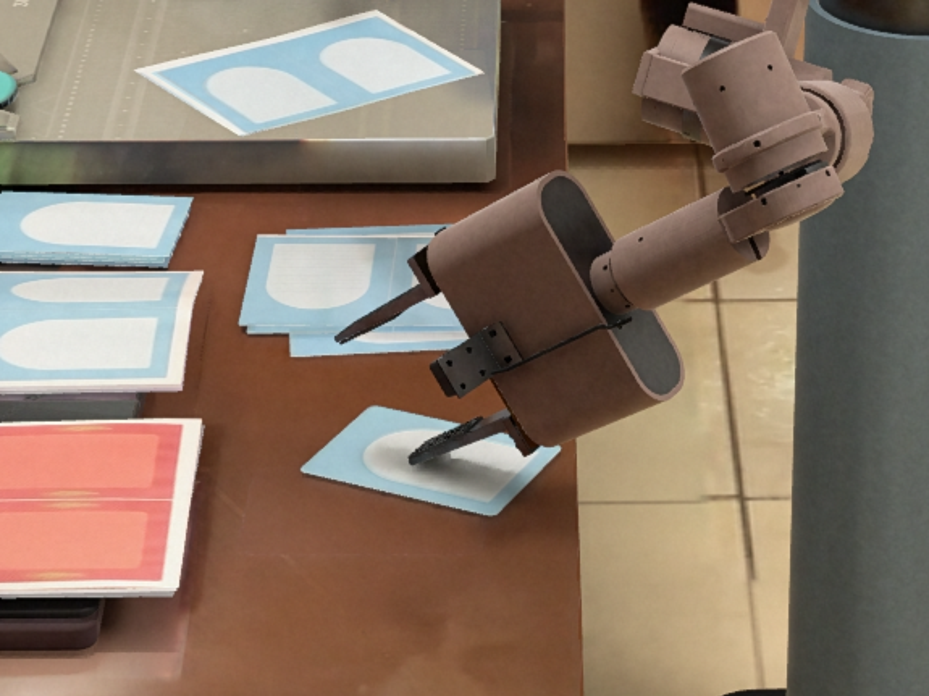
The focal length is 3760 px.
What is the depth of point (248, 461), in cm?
235.8
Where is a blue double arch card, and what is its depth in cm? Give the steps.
Pixel: (320, 283)
Endpoints: (247, 281), (390, 281)
Size in pixels = 390 − 247 = 143 px
Actual size ≈ 9.8 cm
Depth = focal length × actual size / size in pixels = 3760 × 9.8 / 143 = 257.7 cm
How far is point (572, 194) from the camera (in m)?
2.232
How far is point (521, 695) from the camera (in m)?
2.120
